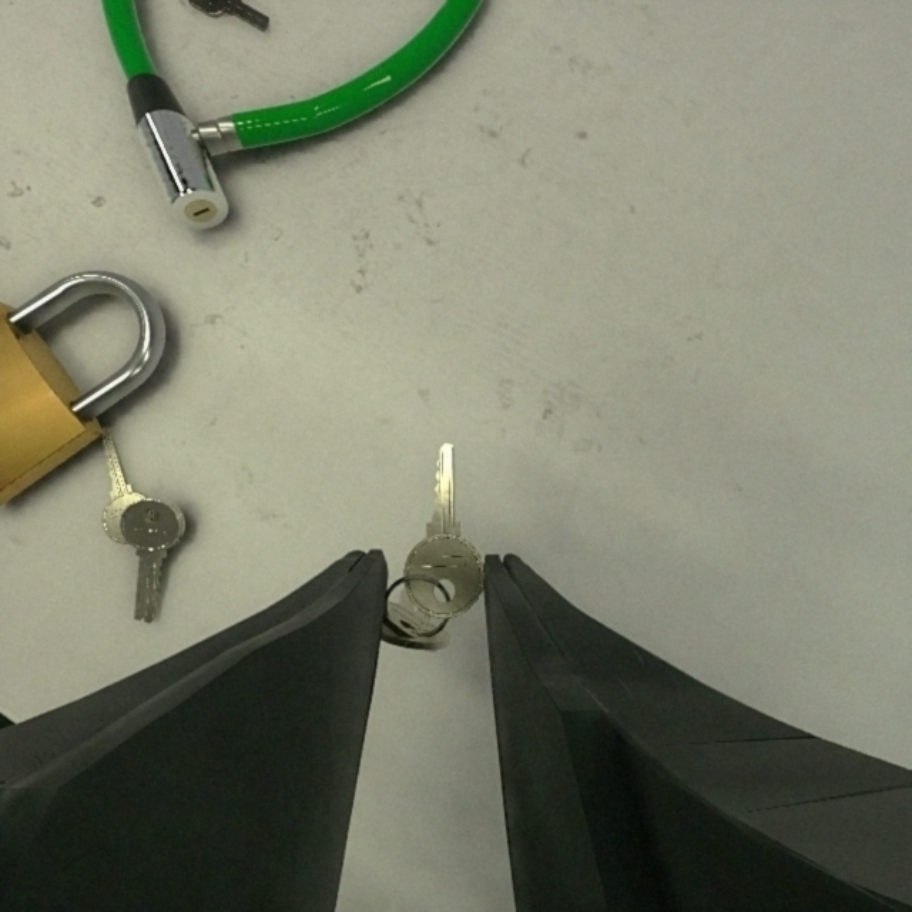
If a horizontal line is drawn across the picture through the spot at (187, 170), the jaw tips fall below it.
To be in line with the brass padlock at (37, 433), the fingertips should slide 15.8 cm to the left.
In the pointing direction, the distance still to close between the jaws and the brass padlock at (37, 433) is 7.1 cm.
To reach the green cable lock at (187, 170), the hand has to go left.
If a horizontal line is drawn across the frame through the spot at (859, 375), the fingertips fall below it.
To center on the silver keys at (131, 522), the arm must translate left.
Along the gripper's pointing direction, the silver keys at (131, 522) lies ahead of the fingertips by 4.8 cm.
